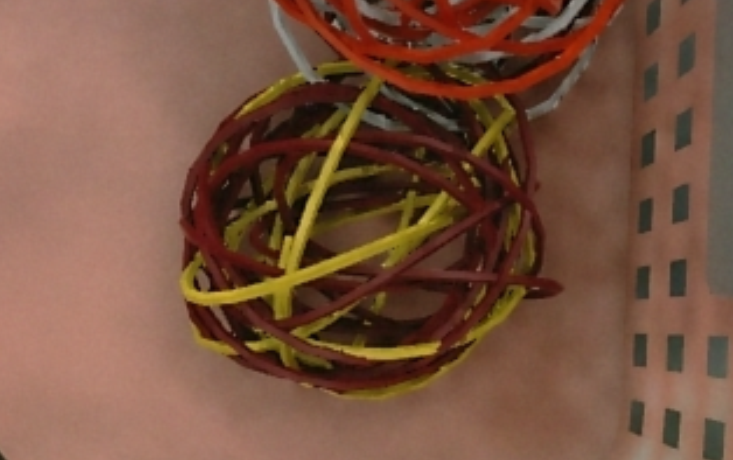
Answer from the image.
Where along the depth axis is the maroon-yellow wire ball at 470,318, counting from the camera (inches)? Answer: 7.1
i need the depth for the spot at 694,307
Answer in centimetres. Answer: 17.7
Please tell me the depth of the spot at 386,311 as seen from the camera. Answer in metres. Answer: 0.216
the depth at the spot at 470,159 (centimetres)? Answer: 17.7
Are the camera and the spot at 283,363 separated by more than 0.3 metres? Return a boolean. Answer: False
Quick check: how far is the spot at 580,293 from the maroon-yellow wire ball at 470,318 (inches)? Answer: 1.9
